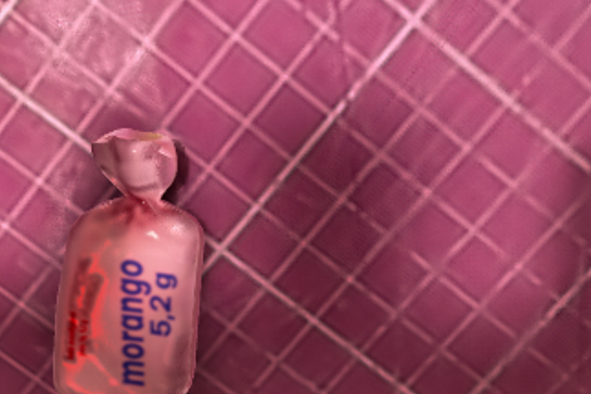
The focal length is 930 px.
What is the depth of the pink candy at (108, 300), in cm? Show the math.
True span: about 2.2 cm
Opposite edges: (57, 297), (199, 308)
Span in pixels = sqrt((199 - 57)^2 + (308 - 297)^2) = 142 px
Distance = focal length * true span / span in pixels = 930 * 2.2 / 142 = 14.4 cm
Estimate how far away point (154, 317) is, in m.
0.147
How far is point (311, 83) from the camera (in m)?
0.149
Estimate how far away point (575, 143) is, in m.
0.151
